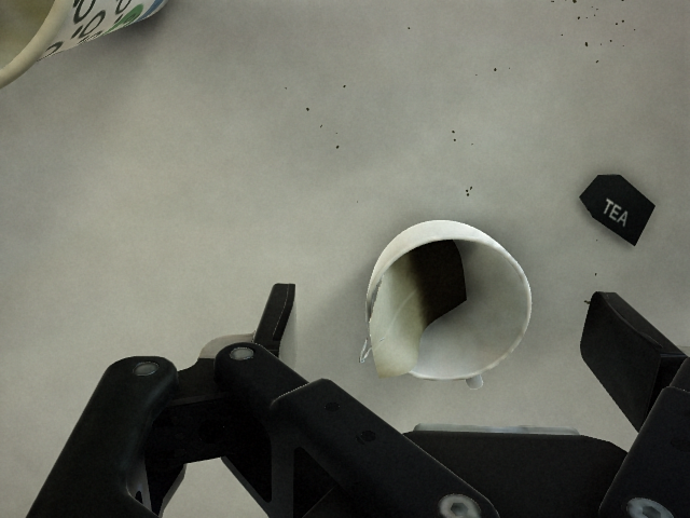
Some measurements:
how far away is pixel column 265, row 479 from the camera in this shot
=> Its depth is about 11.1 centimeters.
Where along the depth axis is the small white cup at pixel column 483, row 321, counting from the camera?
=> 22.8 centimeters.
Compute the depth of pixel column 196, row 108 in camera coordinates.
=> About 22.6 centimeters.
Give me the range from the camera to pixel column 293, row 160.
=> Roughly 23.3 centimeters from the viewpoint.
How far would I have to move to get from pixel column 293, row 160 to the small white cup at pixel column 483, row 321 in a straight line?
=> About 10.6 centimeters apart.
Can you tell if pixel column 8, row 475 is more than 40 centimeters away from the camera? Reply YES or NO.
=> NO.
